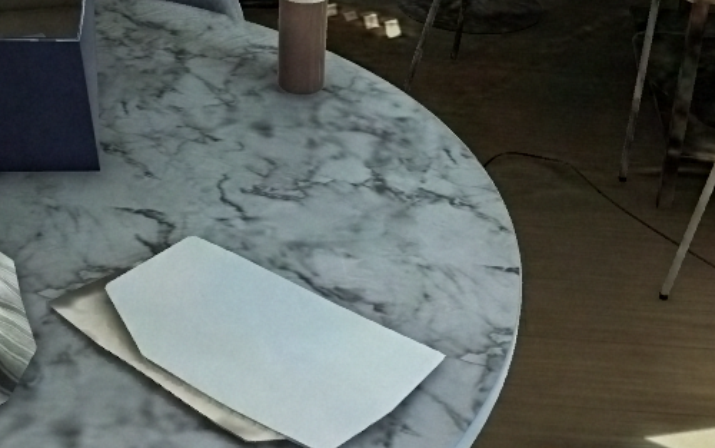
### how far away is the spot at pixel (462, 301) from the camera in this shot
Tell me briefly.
Maybe 101.1 centimetres.

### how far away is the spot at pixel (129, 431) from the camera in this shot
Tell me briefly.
Maybe 86.6 centimetres.

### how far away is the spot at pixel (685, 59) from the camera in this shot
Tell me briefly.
Maybe 254.8 centimetres.

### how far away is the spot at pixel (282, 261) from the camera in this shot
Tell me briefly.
Maybe 104.8 centimetres.

